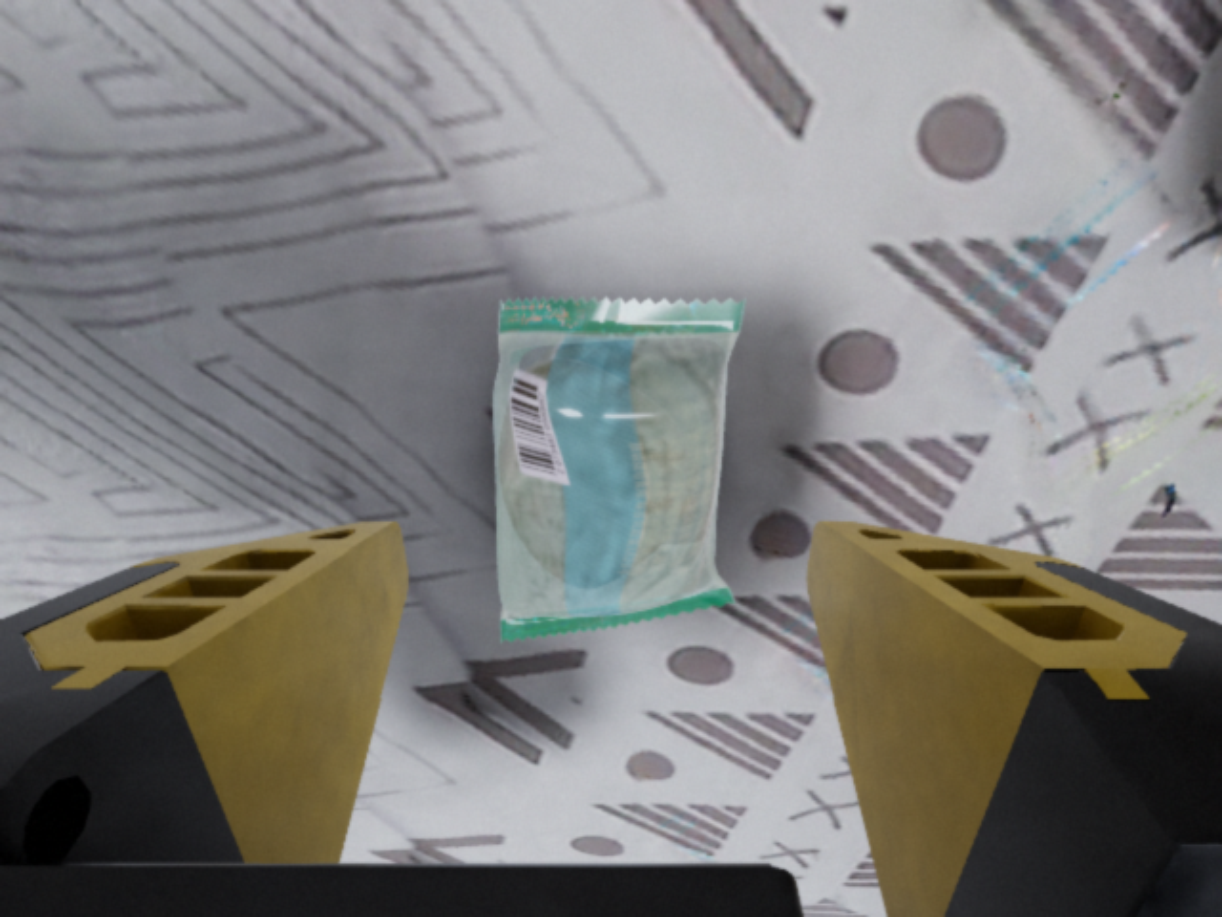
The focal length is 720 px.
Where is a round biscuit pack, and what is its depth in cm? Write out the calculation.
Location: (568, 434)
Opposite edges: (494, 469), (719, 472)
Size in the image = √((719 − 494)² + (472 − 469)²) = 225 px
True size ≈ 4.4 cm
Distance = focal length × true size ÷ size in the image = 720 × 4.4 ÷ 225 = 14.1 cm
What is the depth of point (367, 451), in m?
0.163
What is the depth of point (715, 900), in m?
0.041
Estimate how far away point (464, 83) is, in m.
0.125
